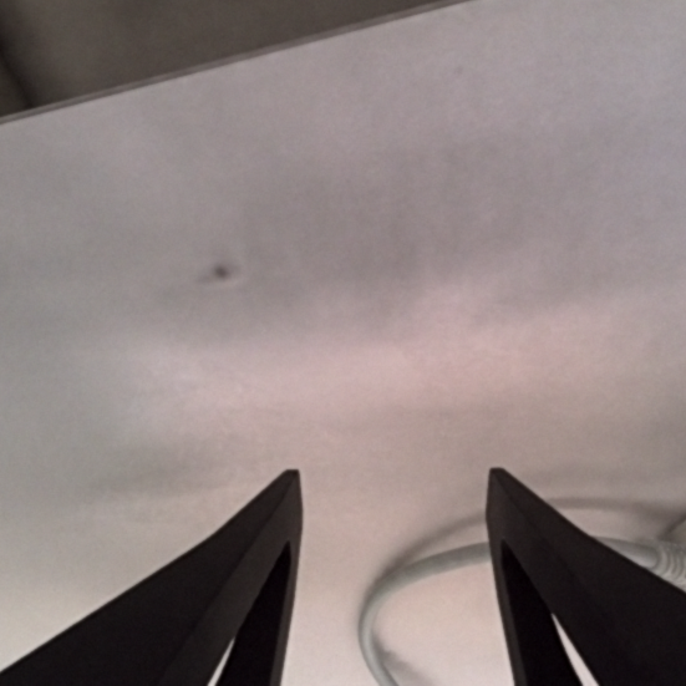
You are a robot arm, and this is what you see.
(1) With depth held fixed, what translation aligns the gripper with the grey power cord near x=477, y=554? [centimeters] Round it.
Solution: Before approaching the grey power cord near x=477, y=554, the arm must first move 3 centimetres right and 7 centimetres down.
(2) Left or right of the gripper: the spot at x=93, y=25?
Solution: From the hand's current position, the spot at x=93, y=25 is to the left.
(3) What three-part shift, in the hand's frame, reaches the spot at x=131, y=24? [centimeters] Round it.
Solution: Along the gripper's own axes, the spot at x=131, y=24 is offset from the fingertips by 9 centimetres left, 10 centimetres up and 12 centimetres forward.
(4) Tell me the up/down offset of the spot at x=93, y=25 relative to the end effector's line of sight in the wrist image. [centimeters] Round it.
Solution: To line the gripper up with the spot at x=93, y=25 in its own frame, it must move 10 centimetres up.
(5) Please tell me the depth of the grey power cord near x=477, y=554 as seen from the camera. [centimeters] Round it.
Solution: The z-distance from the camera to the grey power cord near x=477, y=554 is 18 centimetres.
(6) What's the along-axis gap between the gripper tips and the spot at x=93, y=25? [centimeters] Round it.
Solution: The forward offset of the spot at x=93, y=25 from the gripper's fingertips along the gripper's pointing direction is 12 centimetres.
